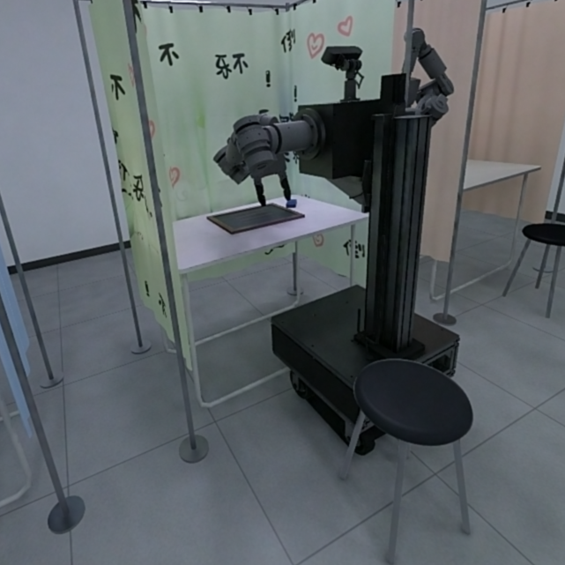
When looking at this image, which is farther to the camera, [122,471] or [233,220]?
[233,220]

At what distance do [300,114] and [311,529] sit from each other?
1344mm

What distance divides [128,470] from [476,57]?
91.36 inches

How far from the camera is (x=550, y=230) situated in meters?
2.345

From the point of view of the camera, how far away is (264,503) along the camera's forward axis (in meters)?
1.395

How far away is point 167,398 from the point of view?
5.885ft

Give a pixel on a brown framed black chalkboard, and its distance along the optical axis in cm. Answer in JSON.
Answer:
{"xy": [273, 214], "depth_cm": 185.7}

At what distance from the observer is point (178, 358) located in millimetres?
1342

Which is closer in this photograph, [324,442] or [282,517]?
[282,517]

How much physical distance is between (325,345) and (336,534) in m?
0.570

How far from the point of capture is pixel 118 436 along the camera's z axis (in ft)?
5.249

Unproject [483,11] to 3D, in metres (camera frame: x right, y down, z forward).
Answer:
(0.875, -1.219, 1.628)

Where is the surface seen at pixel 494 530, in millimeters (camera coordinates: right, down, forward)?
(622, 732, 1372)

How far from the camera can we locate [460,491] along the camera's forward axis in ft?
4.226

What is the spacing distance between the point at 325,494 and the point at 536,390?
110.1cm

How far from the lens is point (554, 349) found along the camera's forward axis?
7.081 ft

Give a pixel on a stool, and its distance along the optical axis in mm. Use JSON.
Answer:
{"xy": [429, 393], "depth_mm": 1197}

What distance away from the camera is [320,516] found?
1370 millimetres

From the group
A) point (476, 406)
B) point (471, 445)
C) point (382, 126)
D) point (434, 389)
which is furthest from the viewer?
point (476, 406)
